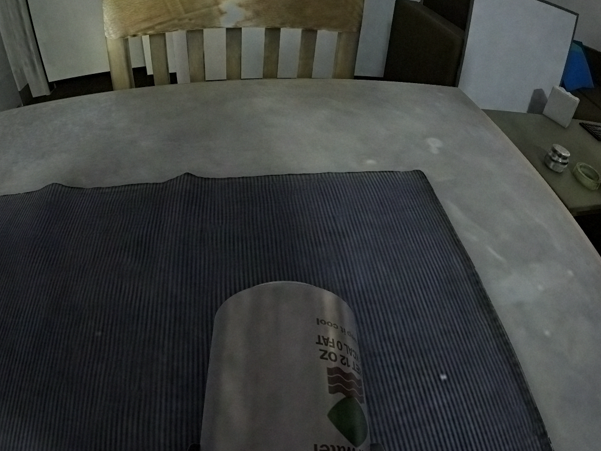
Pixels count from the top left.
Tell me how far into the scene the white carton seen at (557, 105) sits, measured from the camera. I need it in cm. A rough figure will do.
122 cm.
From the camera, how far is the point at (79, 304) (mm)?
It's roughly 217 mm from the lens.
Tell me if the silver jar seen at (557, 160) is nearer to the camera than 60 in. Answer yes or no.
Yes
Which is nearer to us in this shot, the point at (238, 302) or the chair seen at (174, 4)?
It looks like the point at (238, 302) is nearer.
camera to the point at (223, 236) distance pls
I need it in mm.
I'd say 269 mm.
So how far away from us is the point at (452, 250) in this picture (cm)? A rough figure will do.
I'd estimate 27 cm.
